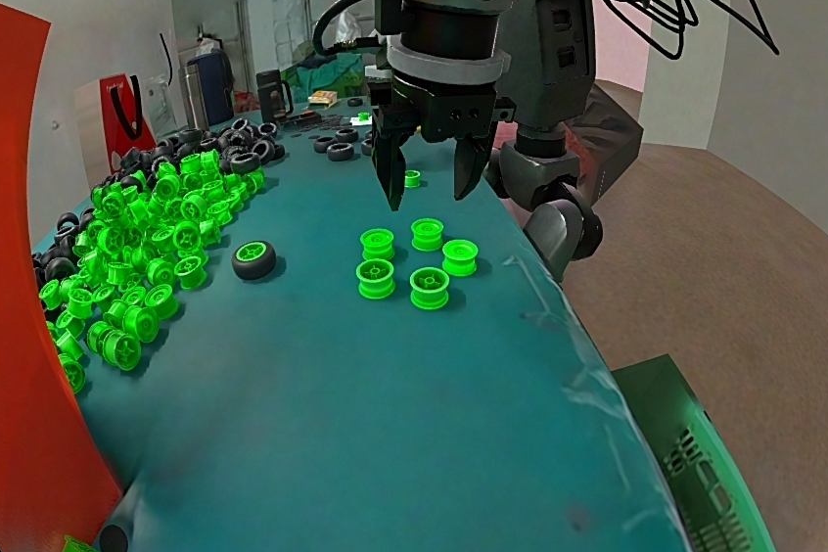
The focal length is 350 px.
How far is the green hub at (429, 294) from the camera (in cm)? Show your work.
Real size ≈ 3.8 cm
Opposite edges: (429, 267), (429, 309)
Size in pixels = 309 - 267 = 42 px
Depth = focal length × real size / size in pixels = 350 × 3.8 / 42 = 31.7 cm
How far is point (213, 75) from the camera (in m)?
0.91
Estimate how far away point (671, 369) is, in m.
0.56
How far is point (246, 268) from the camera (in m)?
0.32
